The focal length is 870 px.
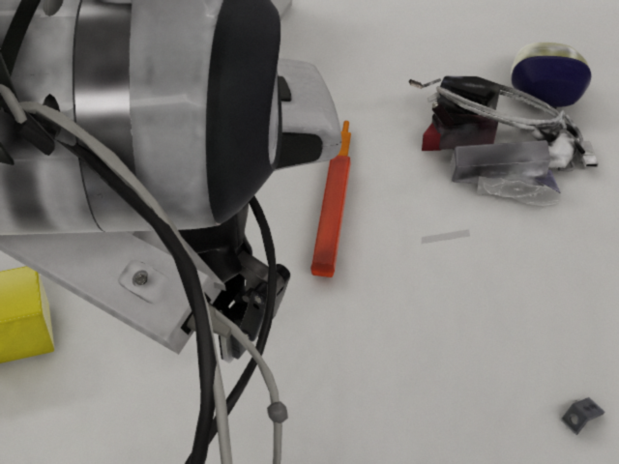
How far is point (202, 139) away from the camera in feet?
0.999

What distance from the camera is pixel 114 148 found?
30.3 cm

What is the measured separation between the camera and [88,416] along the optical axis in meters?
0.630

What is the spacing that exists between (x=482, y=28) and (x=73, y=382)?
601 mm

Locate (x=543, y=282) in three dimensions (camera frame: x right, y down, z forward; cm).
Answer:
(19.5, 4.2, 72.7)

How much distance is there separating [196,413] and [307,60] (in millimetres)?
439

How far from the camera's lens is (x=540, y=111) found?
0.881 m

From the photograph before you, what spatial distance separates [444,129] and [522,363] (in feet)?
0.813

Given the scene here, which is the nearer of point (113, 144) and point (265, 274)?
point (113, 144)

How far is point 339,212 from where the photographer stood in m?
0.753

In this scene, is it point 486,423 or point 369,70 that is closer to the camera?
point 486,423

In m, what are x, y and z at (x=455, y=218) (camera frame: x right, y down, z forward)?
(0.130, -0.012, 0.775)

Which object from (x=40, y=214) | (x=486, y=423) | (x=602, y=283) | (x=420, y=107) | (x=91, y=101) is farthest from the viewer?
(x=420, y=107)

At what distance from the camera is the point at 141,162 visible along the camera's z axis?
1.005 ft

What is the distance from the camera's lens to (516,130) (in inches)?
33.82

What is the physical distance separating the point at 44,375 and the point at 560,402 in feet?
1.268

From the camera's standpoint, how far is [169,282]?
411 millimetres
